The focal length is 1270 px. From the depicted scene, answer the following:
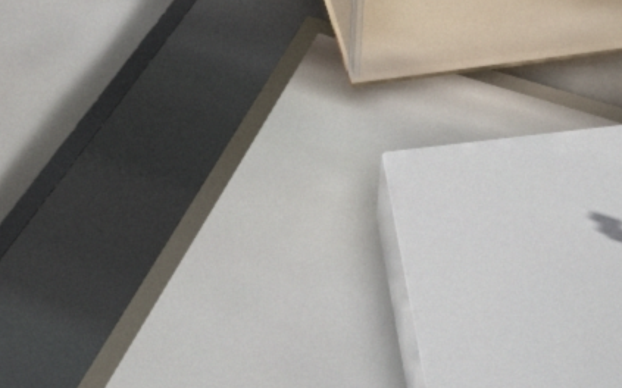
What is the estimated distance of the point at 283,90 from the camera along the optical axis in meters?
0.324

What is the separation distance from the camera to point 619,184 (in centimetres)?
27.4

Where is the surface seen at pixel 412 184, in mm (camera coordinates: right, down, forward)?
(22, -2, 273)

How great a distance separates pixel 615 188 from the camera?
0.273 metres

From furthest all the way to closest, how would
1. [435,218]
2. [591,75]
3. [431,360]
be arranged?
[591,75] > [435,218] > [431,360]

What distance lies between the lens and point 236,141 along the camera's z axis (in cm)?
31.2

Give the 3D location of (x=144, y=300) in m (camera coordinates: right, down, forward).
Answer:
(-0.037, 0.024, 0.281)

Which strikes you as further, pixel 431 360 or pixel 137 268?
pixel 137 268

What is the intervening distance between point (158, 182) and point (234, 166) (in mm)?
19

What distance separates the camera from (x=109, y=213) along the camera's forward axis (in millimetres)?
297

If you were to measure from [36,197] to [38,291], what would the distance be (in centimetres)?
2.7

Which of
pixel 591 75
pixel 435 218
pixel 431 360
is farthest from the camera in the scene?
pixel 591 75

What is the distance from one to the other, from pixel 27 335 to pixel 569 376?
11.5 cm

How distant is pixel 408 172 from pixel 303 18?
0.270 ft

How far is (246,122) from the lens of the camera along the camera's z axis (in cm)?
31.6

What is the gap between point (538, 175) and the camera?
0.904 feet

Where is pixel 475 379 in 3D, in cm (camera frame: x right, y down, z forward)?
(3.1, 3.5, 24.2)

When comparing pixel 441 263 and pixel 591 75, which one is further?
pixel 591 75

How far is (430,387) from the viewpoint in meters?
0.241

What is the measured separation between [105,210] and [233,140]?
37 mm

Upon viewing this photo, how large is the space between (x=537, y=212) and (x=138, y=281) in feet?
0.291

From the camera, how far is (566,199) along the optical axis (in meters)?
0.271

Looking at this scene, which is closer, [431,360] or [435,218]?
[431,360]
